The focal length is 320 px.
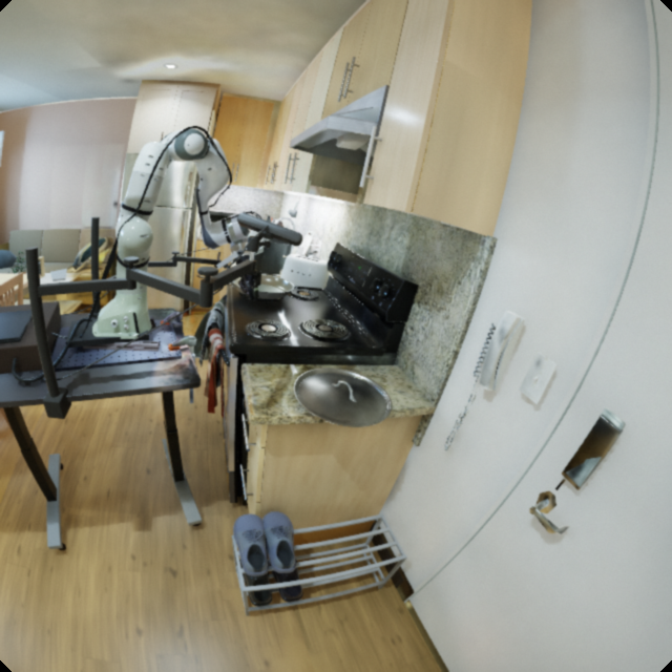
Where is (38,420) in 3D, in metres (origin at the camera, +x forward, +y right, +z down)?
(1.412, -1.943, 0.552)

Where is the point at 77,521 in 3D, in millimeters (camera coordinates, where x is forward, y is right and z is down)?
(1004, -1240, 888)

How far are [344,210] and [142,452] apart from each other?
6.166ft

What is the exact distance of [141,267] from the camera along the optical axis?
2.861 ft

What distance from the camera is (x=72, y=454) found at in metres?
1.333

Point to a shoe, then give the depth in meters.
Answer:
(279, 533), 0.945 meters

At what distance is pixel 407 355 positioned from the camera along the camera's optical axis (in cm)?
122.3

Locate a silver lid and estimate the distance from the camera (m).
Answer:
(334, 387), 1.008 m

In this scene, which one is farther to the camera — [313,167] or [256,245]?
[313,167]

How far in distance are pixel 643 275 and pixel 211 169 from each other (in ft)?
4.040

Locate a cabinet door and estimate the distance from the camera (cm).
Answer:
[423, 81], 62.4 cm

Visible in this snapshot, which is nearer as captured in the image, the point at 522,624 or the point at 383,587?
the point at 522,624

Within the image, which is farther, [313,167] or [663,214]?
[313,167]

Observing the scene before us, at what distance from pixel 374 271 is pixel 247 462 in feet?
3.233

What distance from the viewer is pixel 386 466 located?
1193mm

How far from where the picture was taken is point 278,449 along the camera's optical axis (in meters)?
0.965

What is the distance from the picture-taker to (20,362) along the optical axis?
2.116ft

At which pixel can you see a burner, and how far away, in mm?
[267,328], 1197 mm

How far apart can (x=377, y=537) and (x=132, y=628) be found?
119.6 cm

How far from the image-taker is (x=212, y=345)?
117.6 centimetres

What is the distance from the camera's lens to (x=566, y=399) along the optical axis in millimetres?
613
